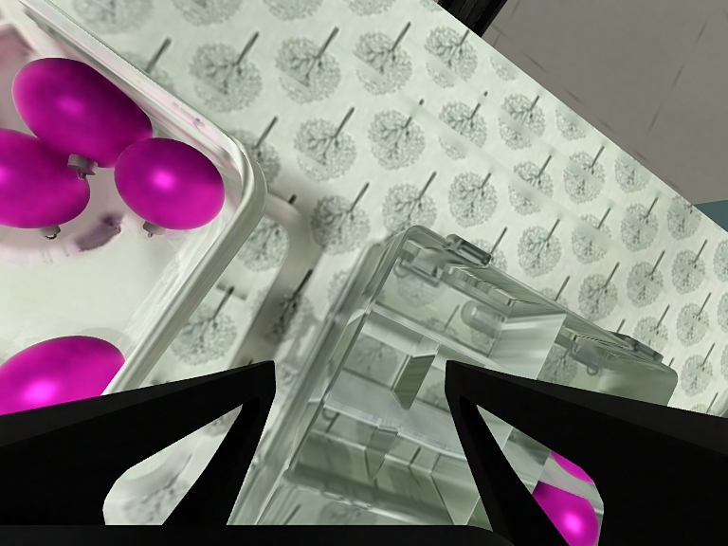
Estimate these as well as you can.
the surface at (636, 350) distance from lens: 20.3 centimetres.
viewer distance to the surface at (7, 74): 13.0 centimetres.
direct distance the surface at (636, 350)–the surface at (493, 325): 11.0 centimetres.
